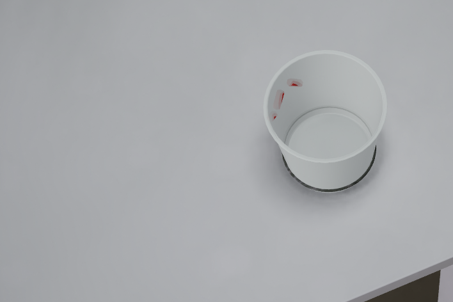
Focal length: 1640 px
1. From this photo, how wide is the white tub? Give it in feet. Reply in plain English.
0.4ft, roughly.
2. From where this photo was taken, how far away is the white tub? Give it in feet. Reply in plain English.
I'd say 5.4ft.
